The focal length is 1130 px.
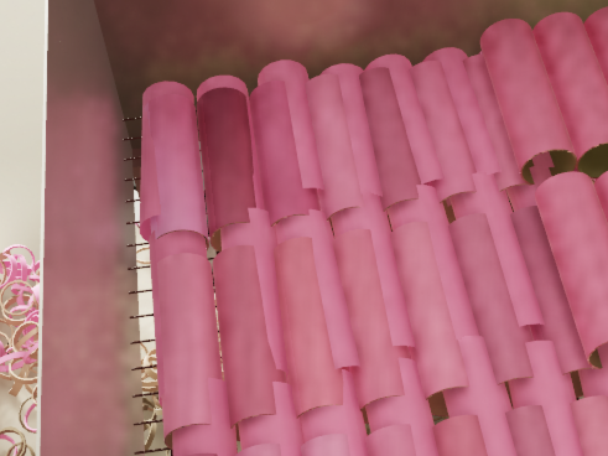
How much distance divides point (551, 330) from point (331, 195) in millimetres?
239

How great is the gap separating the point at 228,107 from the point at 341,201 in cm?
16.2

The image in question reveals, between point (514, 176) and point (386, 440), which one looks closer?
point (386, 440)

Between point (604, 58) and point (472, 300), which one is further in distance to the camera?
point (604, 58)

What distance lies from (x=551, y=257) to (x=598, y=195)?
7.2 cm

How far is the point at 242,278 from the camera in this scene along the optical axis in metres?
1.003

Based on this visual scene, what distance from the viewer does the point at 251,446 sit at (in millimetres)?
911

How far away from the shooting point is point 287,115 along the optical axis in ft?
3.654

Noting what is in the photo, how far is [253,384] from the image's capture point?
94.2 centimetres

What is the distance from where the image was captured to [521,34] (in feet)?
3.613

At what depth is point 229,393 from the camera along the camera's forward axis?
0.951 metres

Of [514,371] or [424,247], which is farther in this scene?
[424,247]

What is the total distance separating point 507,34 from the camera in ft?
3.613

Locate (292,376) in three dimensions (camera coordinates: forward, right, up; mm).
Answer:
(958, -9, -124)

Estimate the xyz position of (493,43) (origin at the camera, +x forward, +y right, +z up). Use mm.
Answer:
(1105, 186, 180)

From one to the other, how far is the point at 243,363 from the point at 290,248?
12.2 centimetres

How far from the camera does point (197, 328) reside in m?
0.978
